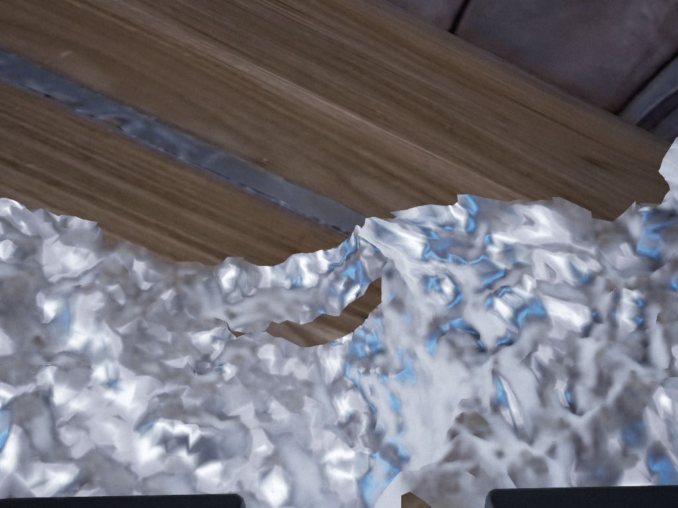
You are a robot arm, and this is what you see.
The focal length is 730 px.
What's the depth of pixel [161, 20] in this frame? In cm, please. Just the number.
44.7
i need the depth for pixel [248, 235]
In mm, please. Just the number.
355
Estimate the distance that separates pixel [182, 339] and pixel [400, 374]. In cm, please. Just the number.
6.8
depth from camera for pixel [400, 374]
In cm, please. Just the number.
21.3
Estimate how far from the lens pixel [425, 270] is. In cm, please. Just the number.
20.6
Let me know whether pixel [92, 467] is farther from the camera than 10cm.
Yes.
